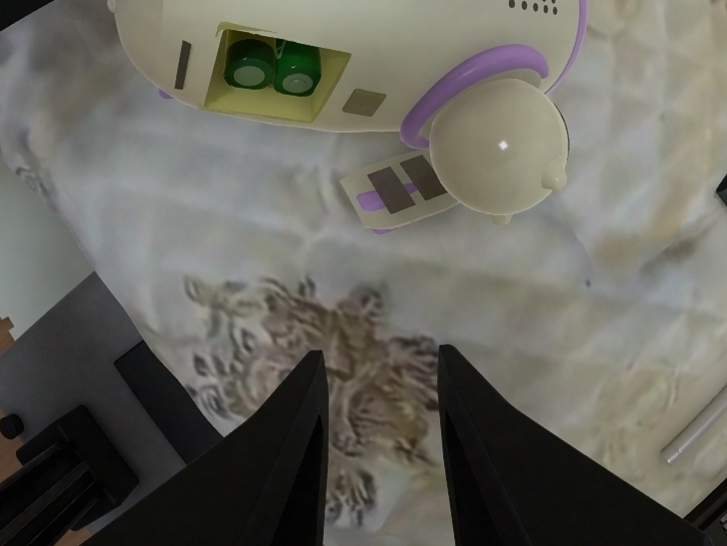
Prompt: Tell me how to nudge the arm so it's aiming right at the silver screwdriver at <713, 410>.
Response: Right: 17 cm and down: 9 cm.

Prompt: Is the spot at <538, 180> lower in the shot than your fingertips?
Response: No.

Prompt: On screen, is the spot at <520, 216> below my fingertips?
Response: No.

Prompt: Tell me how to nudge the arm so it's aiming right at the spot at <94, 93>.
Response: Left: 13 cm and up: 4 cm.

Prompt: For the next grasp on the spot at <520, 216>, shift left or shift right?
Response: Right.

